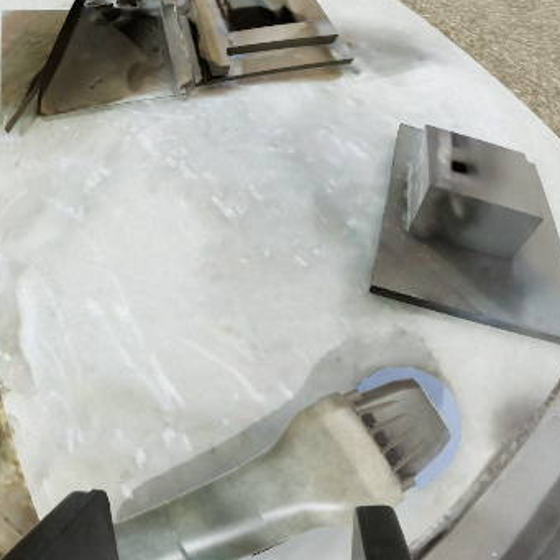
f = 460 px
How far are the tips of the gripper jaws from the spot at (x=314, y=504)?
Around 7.4 inches, I'd say.
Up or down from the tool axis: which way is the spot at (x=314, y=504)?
For pointing at the spot at (x=314, y=504), the required vertical shift in the end effector's frame is down.
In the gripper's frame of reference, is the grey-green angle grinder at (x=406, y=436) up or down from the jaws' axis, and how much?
The up/down offset of the grey-green angle grinder at (x=406, y=436) from the tool axis, in the tool frame, is 2.1 inches down.
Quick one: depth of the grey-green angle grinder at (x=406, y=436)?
Roughly 9.7 inches from the viewpoint.
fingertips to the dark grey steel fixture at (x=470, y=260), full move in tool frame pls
The fingertips need to go 6.6 inches right, 2.1 inches up and 13.2 inches forward.
